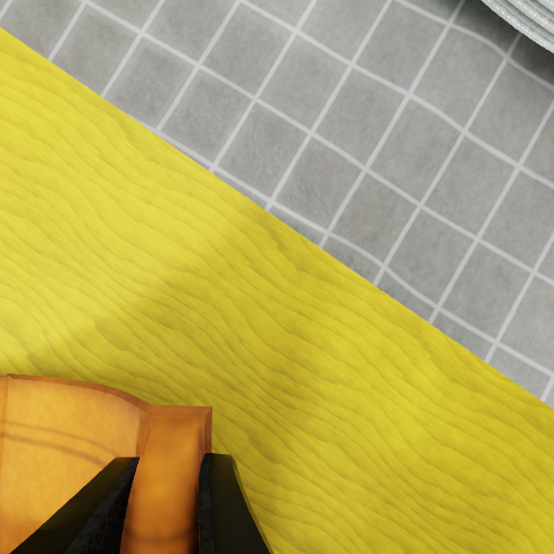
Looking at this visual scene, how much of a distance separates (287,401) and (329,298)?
0.038 metres

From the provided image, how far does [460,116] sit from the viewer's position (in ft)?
0.756

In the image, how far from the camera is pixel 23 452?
0.309 ft

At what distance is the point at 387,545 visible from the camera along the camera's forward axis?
0.401 ft

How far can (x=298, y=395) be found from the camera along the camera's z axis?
121mm

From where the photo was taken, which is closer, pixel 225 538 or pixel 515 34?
pixel 225 538

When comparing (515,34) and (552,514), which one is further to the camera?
(515,34)

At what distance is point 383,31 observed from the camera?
8.99 inches

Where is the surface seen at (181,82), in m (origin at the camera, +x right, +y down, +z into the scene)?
(-0.059, -0.114, 0.205)

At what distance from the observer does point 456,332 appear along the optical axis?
22.3cm

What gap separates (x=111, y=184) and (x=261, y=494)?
0.382 feet

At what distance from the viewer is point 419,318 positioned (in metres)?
0.130

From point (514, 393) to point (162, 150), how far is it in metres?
0.146

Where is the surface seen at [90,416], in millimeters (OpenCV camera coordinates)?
(-51, 38, 87)

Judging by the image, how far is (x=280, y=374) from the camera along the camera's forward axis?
120 millimetres

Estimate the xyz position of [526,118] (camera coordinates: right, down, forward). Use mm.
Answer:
(143, -92, 239)

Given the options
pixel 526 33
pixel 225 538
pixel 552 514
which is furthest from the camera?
pixel 526 33

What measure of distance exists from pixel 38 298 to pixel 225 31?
0.625 feet

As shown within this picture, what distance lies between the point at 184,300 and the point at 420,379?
85 mm

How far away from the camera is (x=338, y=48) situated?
22.3cm

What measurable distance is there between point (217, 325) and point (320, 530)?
0.077 metres

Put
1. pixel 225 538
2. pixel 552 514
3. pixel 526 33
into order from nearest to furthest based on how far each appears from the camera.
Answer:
1. pixel 225 538
2. pixel 552 514
3. pixel 526 33
